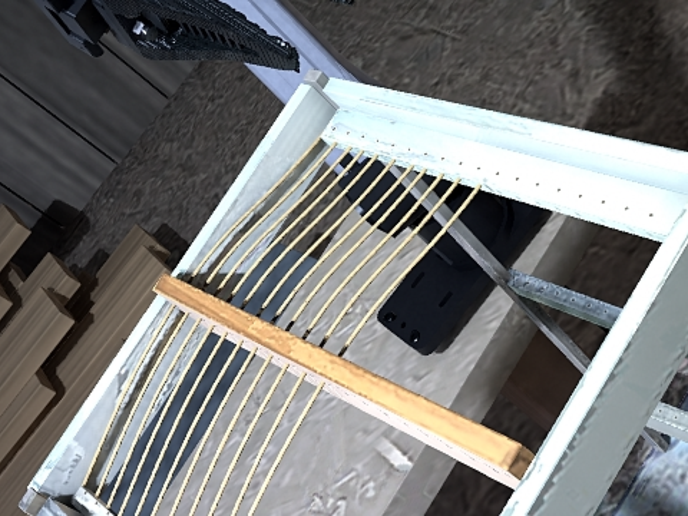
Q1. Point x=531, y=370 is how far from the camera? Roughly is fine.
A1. 44 inches.

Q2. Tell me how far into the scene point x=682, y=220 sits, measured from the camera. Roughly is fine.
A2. 14 inches.

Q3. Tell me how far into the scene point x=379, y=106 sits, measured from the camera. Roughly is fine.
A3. 19 inches.

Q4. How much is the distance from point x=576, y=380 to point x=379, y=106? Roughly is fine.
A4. 29 inches.

